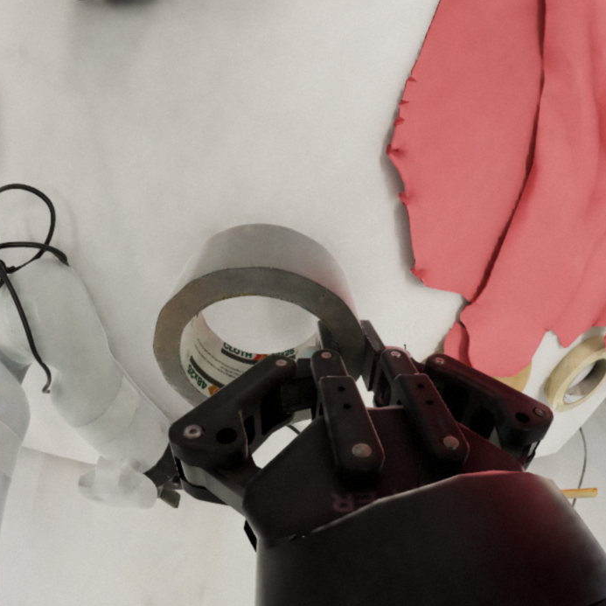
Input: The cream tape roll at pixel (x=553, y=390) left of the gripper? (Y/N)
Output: N.
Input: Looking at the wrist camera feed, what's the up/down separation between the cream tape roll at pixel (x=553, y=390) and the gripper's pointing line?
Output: Just 11.5 centimeters down.
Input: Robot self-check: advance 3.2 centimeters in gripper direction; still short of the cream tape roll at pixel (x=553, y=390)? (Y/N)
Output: Y.
